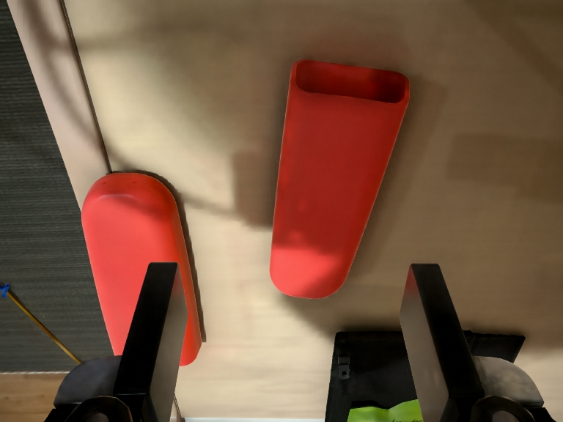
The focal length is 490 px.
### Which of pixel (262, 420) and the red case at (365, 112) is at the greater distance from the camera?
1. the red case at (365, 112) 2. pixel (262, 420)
2

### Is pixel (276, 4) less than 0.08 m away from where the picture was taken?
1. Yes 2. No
2

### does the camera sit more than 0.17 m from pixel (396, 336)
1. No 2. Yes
2

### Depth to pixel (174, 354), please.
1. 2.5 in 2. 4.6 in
2

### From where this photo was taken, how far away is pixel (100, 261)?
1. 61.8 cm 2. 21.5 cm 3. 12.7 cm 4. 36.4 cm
2

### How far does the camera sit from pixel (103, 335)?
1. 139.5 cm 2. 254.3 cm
1

